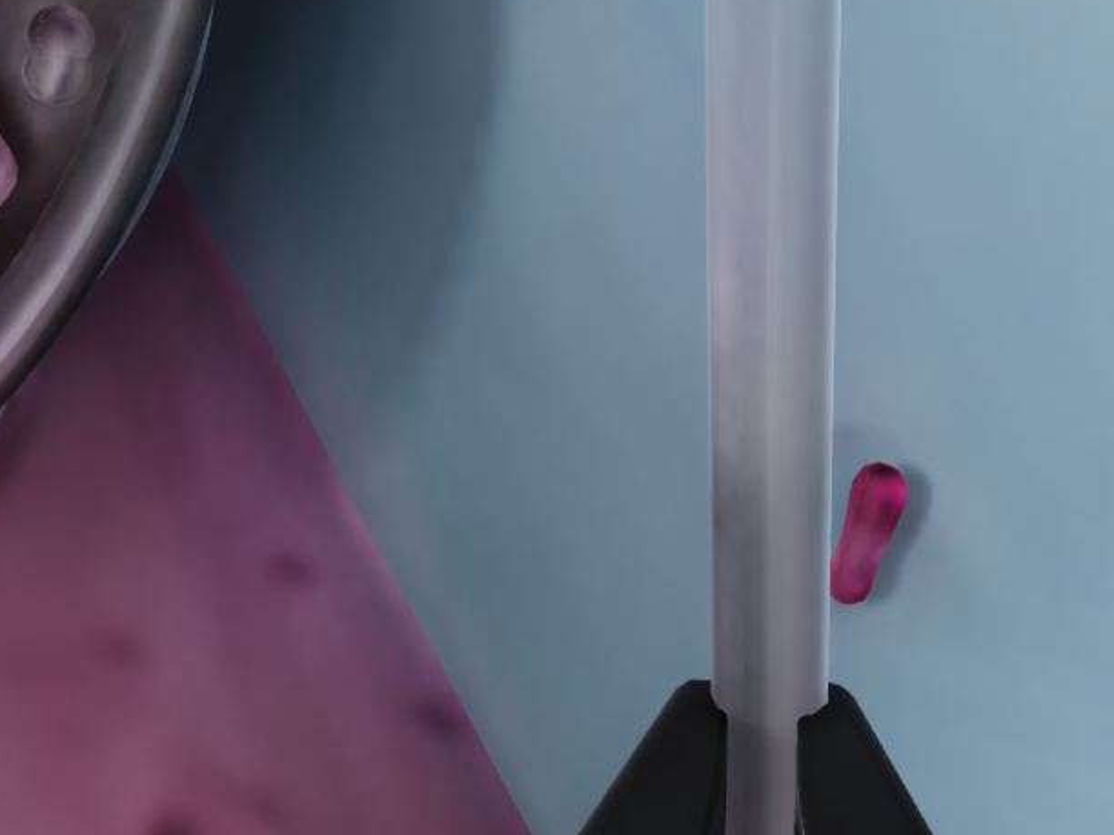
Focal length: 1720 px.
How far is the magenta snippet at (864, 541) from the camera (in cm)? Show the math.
Actual span ~ 1.4 cm
Edge pixels: (848, 603), (886, 463)
Apparent span = sqrt((886 - 848)**2 + (603 - 463)**2) = 145 px
Distance from the camera = focal length * actual span / apparent span = 1720 * 1.4 / 145 = 16.6 cm
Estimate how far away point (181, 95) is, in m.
0.161
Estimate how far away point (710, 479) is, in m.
0.098
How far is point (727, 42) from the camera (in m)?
0.088
